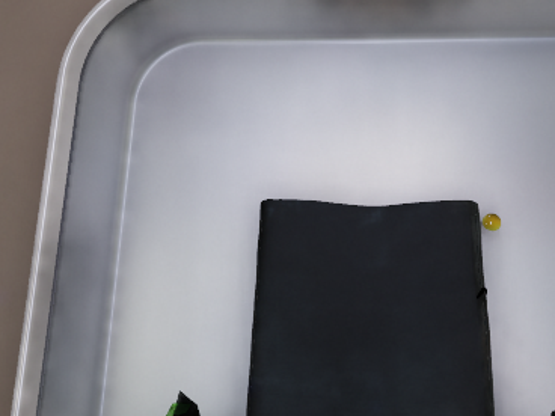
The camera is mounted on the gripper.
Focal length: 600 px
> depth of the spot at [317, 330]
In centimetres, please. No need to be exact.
I'd say 20 cm.
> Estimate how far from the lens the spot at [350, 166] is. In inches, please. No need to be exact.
The camera is 9 in from the spot at [350, 166].
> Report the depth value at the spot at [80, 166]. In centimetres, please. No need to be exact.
Roughly 24 cm.
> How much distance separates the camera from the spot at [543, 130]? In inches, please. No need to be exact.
Approximately 9 in.
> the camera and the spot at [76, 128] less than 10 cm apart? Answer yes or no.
no
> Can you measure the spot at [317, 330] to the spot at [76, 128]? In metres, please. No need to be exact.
About 0.12 m, straight-line.
